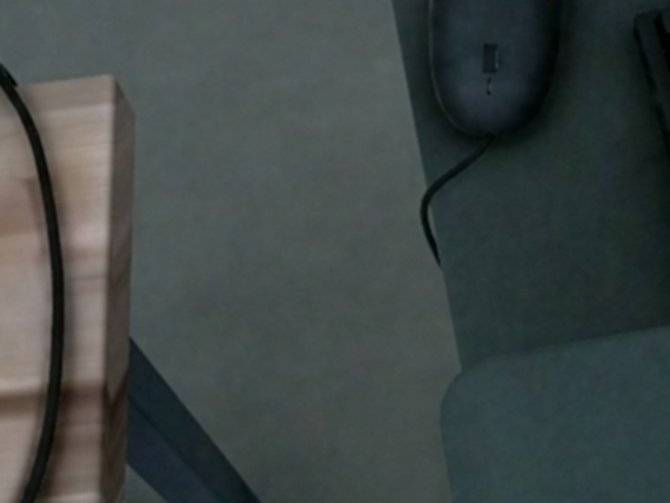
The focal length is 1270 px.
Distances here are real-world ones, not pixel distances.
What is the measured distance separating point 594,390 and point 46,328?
0.32 metres

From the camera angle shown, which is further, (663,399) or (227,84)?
(227,84)

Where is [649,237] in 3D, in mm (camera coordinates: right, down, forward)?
(134, -6, 538)

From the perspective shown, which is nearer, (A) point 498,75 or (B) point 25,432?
(A) point 498,75

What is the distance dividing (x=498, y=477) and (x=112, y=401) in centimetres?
26.9

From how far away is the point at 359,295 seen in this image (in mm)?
1535

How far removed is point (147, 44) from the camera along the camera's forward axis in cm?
174.6

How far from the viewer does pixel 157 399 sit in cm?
98.5

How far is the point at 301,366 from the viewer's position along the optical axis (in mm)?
1507

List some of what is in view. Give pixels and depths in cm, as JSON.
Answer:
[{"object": "computer mouse", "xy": [493, 87], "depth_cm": 55.3}]

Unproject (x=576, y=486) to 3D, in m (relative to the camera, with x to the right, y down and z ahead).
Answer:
(0.082, 0.079, 0.430)

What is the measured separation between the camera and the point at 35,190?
68.9 cm

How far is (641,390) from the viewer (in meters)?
0.44

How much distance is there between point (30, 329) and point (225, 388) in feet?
2.84

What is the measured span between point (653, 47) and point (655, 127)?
0.04m

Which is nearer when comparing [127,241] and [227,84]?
[127,241]

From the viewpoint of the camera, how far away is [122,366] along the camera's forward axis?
669mm

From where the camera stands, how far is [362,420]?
4.812ft
